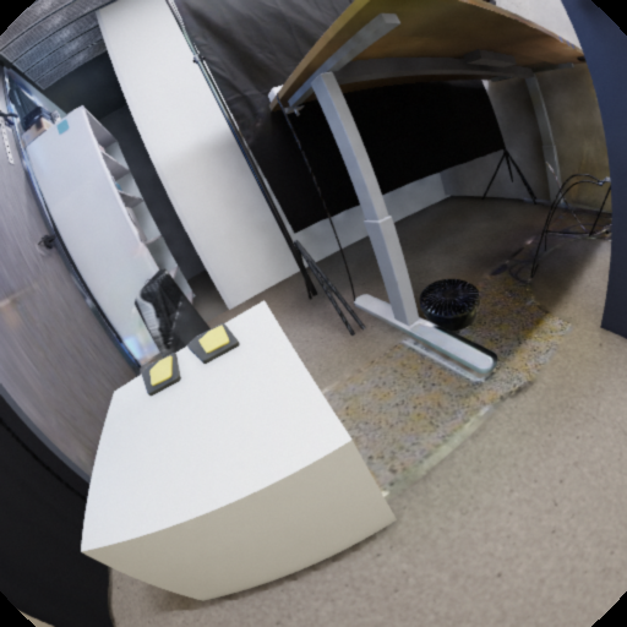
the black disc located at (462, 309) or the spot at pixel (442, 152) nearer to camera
the black disc located at (462, 309)
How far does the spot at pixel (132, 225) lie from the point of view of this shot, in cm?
137.4 cm
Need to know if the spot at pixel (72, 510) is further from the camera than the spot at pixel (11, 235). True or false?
false
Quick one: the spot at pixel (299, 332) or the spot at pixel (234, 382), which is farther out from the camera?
the spot at pixel (299, 332)
